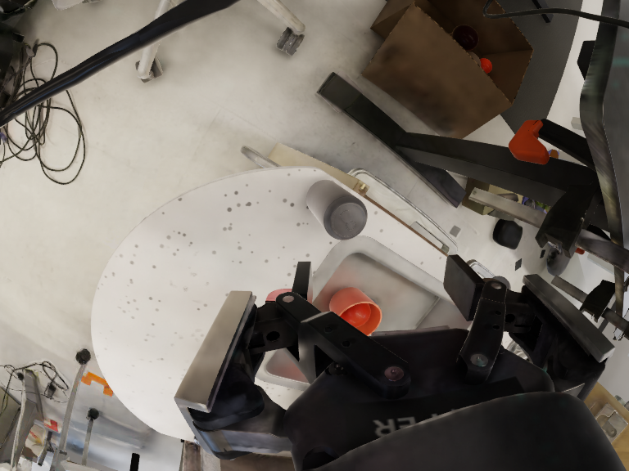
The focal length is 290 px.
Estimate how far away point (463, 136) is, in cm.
77.9
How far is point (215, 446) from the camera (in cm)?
6.3
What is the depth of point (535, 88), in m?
0.834
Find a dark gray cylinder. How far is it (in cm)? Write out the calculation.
Pixel: (337, 207)
Edges: (321, 223), (351, 193)
Apparent span = √((351 − 321)² + (223 − 193)²) = 42 px
Physical span ≈ 2.5 cm
Depth = focal length × physical span / apparent span = 290 × 2.5 / 42 = 17.3 cm
